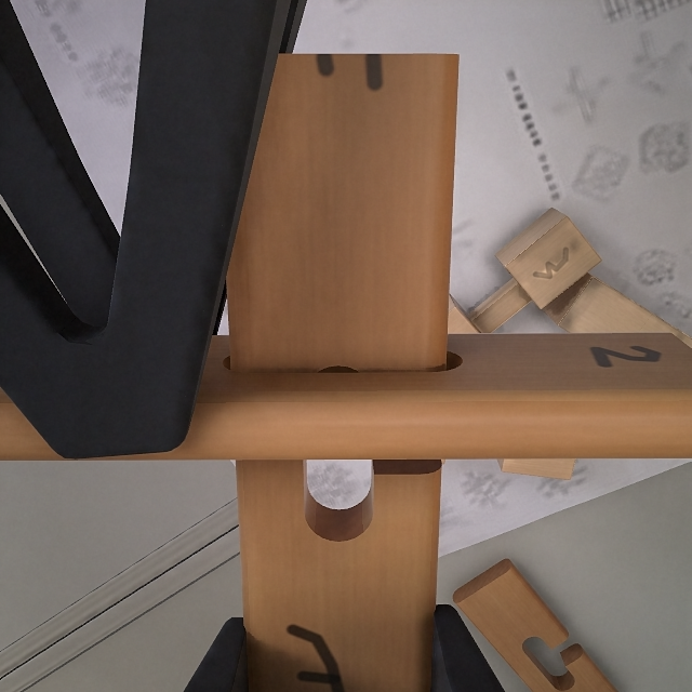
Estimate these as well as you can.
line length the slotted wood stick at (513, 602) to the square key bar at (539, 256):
5.5 in
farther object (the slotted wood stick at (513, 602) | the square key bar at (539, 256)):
the slotted wood stick
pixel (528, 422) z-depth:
3.4 in
